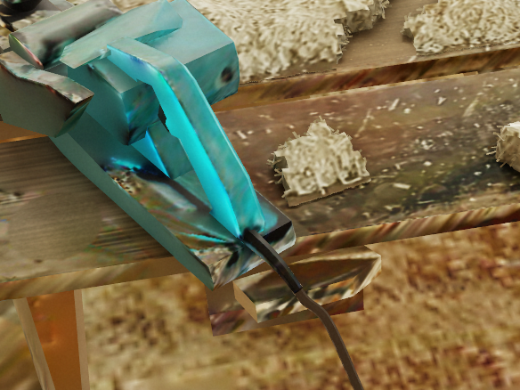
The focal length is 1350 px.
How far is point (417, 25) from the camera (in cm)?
131.6
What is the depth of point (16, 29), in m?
1.221
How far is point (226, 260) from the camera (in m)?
1.096
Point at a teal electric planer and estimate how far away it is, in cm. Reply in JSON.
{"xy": [186, 180], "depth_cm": 115.6}
